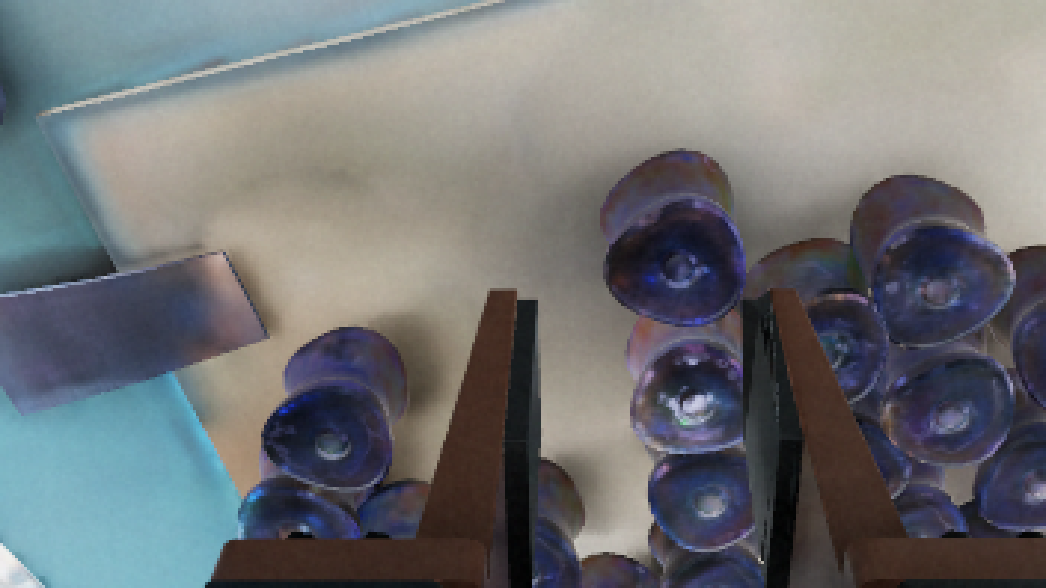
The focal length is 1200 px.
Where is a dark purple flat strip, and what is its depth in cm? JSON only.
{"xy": [34, 340], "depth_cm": 22.6}
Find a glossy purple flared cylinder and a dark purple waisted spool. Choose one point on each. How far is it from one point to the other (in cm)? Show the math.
Glossy purple flared cylinder: at (661, 236), depth ≈ 19.0 cm
Dark purple waisted spool: at (355, 396), depth ≈ 20.6 cm
Gap in the image plane ≈ 5.8 cm
Depth gap = 20.6 - 19.0 = 1.6 cm
Straight-line distance = √(gap in the image plane² + depth gap²) = √(5.8² + 1.6²) = 6.0 cm
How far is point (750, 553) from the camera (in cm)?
22.7
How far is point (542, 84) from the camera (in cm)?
19.9
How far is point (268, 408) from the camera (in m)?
0.232
